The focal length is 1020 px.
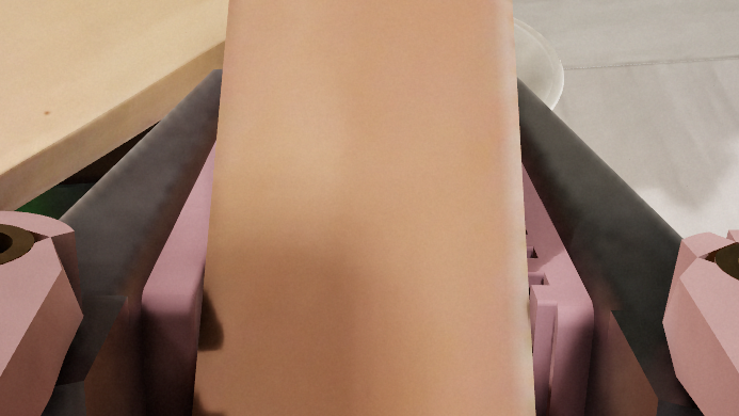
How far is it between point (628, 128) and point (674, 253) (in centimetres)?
41.3

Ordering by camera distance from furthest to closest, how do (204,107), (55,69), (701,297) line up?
(55,69) → (204,107) → (701,297)

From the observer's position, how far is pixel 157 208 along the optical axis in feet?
0.22

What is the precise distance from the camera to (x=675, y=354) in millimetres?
46

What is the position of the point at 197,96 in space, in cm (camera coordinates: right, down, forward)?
(-1.6, -1.1, 9.6)

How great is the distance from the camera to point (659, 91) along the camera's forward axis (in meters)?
0.48

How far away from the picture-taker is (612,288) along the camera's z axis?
5.7 cm

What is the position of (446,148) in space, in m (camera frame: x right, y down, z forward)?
(0.005, -0.004, 0.063)

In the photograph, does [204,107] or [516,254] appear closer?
[516,254]

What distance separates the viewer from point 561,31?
0.51 meters

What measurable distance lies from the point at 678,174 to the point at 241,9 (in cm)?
39.9

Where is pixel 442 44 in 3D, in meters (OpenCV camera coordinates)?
(0.005, -0.011, 0.067)

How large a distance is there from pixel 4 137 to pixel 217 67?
104mm

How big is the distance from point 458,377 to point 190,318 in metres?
0.01

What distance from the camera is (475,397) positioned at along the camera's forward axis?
0.06m

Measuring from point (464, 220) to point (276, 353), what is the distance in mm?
14

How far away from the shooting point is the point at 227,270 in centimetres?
5.9

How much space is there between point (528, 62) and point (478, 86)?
1.255 feet

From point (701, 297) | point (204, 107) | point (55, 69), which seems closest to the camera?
point (701, 297)

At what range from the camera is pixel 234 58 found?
66 mm

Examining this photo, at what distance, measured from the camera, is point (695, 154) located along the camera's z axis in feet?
1.48

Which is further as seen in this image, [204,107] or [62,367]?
[204,107]

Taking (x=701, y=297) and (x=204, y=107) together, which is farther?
(x=204, y=107)
